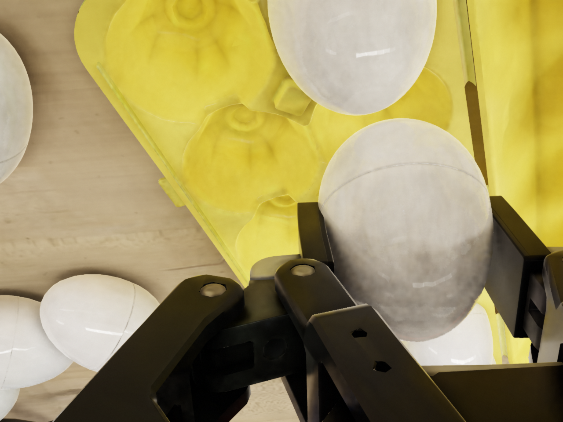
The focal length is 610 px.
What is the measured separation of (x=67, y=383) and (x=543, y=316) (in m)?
0.332

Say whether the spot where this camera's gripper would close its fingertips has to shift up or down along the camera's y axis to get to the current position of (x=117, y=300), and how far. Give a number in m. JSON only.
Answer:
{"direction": "down", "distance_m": 0.036}

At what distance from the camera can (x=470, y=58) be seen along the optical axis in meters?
0.185

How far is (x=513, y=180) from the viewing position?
24.2 cm

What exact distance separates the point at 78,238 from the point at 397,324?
185mm

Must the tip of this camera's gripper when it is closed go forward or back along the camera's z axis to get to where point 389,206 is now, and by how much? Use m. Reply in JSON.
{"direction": "back", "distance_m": 0.033}

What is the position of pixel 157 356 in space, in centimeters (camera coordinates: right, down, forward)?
(-2.1, 2.4, 10.1)

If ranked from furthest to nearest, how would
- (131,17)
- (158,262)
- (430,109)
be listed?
(158,262)
(430,109)
(131,17)

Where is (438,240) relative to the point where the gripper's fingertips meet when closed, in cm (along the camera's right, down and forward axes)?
(0.3, 0.1, -3.6)

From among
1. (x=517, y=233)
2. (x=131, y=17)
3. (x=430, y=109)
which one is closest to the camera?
(x=517, y=233)

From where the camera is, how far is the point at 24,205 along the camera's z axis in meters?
0.262

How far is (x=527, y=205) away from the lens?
0.268 m

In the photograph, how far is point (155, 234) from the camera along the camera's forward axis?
11.14 inches

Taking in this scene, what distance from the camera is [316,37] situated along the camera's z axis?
144mm

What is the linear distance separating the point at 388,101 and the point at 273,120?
0.083 meters

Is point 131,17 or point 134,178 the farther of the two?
point 134,178

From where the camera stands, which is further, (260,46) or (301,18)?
(260,46)

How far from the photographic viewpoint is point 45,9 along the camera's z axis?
195 mm

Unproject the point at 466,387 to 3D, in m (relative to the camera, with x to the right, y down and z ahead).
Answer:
(0.029, 0.028, 0.096)

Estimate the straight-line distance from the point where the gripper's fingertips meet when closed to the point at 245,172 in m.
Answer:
0.077

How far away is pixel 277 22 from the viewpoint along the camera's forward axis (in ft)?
0.511

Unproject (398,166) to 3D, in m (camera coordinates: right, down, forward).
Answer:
(0.028, -0.011, 0.145)

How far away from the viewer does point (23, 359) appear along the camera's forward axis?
28.5 cm

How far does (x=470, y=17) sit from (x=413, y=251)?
0.077 metres

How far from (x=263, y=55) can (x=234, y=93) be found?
0.056ft

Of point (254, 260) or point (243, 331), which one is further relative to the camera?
point (254, 260)

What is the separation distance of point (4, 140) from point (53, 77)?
37 mm
